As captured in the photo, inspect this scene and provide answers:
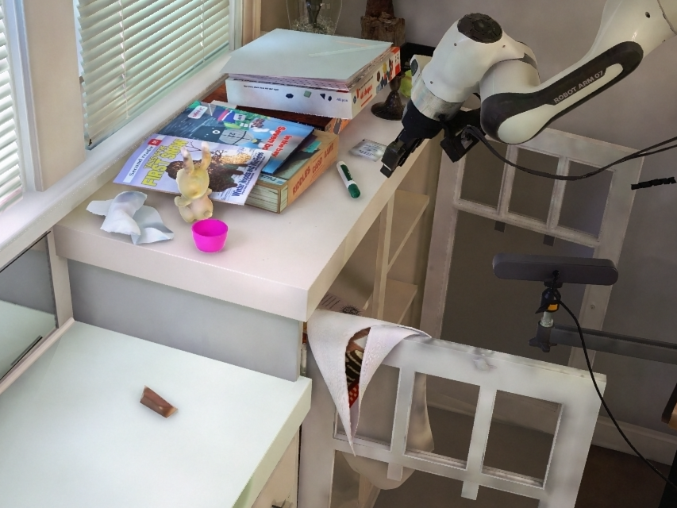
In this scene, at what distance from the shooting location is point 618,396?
2735 mm

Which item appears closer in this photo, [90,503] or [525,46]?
[90,503]

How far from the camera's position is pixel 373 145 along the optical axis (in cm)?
194.1

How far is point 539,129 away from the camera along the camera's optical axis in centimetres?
153.3

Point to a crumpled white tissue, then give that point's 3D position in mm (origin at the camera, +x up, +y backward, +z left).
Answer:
(127, 215), at (62, -1571, 339)

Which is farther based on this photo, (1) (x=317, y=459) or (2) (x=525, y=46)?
(1) (x=317, y=459)

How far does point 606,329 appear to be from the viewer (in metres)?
2.65

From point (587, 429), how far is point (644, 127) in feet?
3.37

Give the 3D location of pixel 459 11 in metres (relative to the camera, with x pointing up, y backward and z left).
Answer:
(0.583, -2.362, -0.292)

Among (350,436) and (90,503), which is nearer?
(90,503)

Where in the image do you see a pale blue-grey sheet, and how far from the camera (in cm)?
(298, 51), 199.7 cm

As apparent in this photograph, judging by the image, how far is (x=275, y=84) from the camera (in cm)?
188.4

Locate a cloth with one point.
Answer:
(355, 352)

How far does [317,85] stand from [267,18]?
541mm

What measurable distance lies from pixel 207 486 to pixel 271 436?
0.14 m

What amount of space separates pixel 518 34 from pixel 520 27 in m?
0.02

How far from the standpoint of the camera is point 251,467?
57.67 inches

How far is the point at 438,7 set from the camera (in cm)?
237.5

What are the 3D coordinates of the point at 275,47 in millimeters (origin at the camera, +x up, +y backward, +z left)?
(428, -2026, 130)

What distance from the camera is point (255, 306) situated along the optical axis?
1.55 metres
